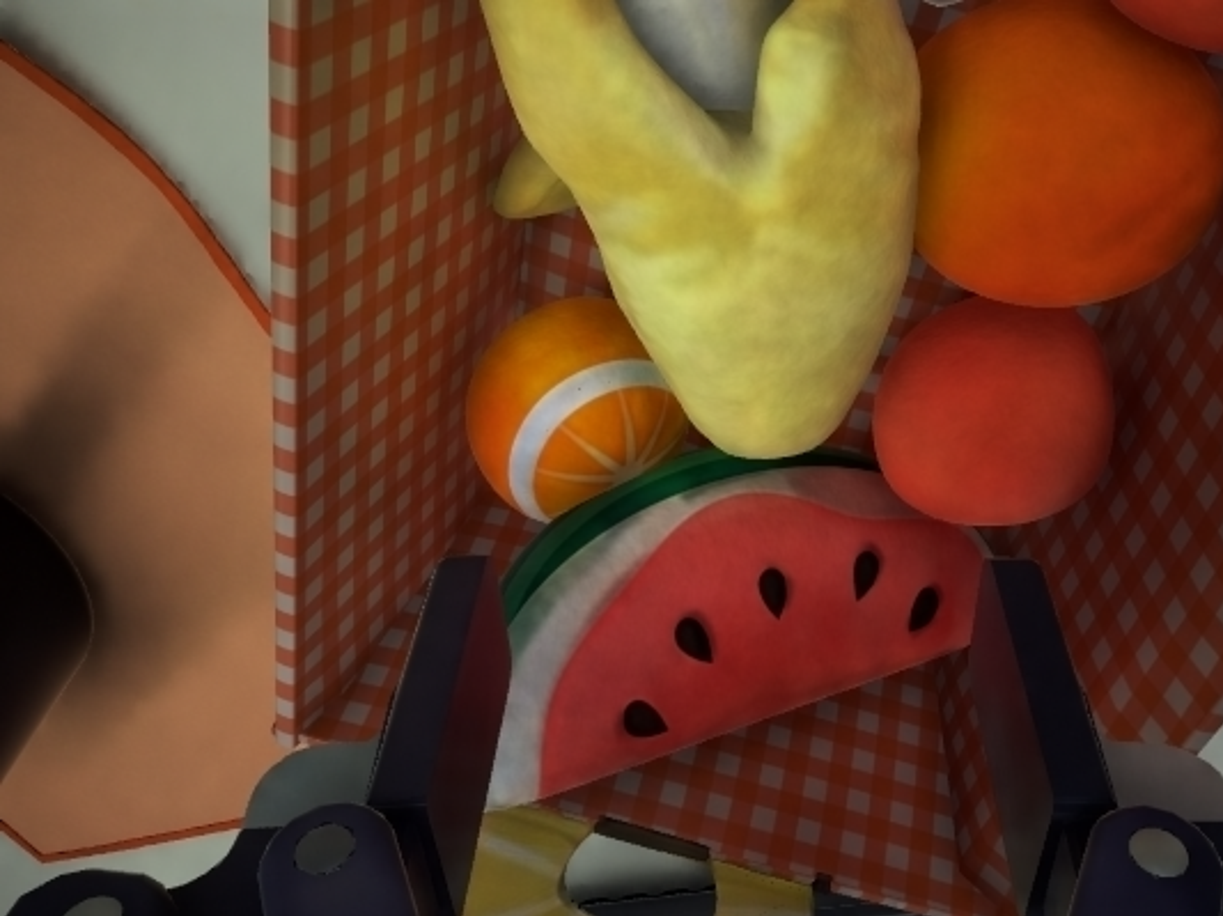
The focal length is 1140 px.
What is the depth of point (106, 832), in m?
0.469
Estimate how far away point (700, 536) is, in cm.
24.0
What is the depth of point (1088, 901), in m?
0.098
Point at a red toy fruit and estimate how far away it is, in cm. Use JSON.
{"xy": [962, 418], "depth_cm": 22.9}
